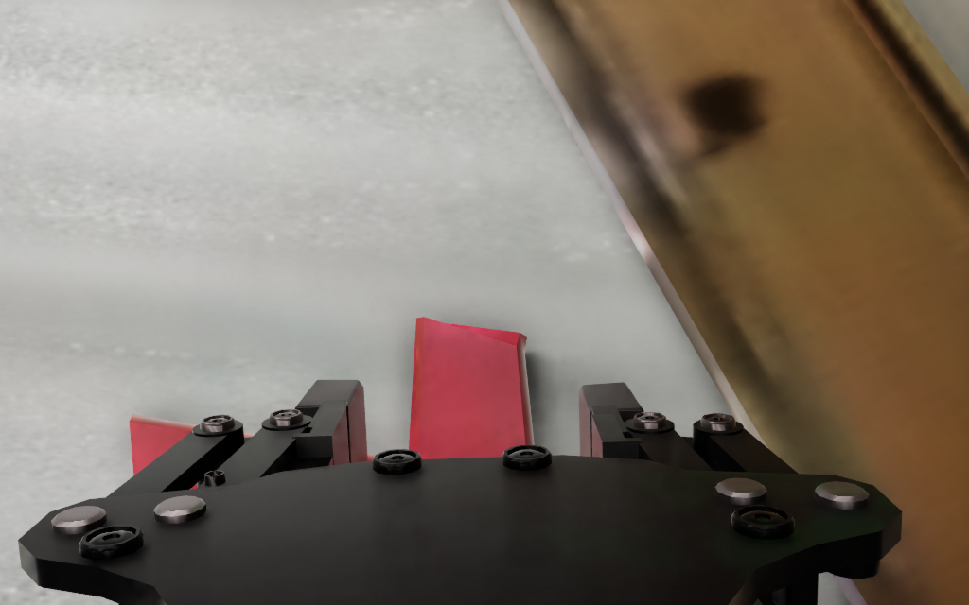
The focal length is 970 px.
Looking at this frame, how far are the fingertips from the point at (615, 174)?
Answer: 6.7 centimetres
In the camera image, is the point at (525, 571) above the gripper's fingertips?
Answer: no
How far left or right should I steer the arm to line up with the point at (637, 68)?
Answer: 3.6 centimetres right
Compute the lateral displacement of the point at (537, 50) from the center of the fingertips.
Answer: 1.4 centimetres right
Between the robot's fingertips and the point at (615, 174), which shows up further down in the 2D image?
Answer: the robot's fingertips
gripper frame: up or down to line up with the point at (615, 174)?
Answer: up
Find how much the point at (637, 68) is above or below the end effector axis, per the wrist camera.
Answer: 6.6 centimetres up
